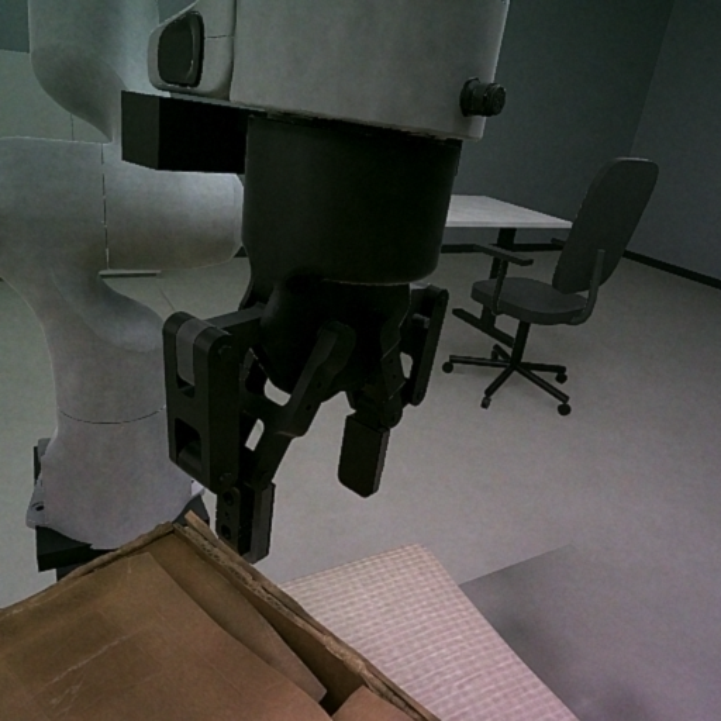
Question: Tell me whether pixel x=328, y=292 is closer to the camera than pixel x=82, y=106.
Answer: yes

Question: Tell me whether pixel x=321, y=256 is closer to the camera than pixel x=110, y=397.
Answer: yes

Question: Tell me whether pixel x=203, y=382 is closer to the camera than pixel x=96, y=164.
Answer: yes

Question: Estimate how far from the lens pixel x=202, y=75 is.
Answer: 205 mm

